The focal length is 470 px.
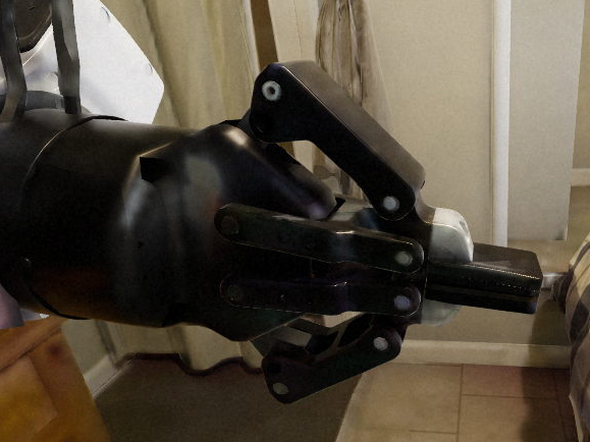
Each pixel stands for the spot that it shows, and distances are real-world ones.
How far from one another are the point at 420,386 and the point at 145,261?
151.7cm

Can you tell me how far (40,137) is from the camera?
6.77 inches

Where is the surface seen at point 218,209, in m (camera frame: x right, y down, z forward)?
(-0.022, -0.003, 0.165)

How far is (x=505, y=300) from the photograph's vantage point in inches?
5.45

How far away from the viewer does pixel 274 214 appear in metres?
0.154

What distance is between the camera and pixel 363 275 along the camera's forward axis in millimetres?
158

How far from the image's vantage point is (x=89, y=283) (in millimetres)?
162

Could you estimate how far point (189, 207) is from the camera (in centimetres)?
17.0

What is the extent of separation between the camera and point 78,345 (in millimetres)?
1842

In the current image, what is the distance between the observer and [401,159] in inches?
5.79

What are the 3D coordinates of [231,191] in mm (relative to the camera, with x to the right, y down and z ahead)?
(-18, -9, 162)

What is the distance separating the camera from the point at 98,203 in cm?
15.6

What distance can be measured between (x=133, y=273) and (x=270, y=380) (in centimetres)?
6.4

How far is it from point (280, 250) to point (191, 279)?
4.3 centimetres

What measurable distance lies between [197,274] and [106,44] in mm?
109

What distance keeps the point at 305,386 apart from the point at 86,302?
0.256ft

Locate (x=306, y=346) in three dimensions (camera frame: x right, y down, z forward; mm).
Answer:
(7, 50, 186)
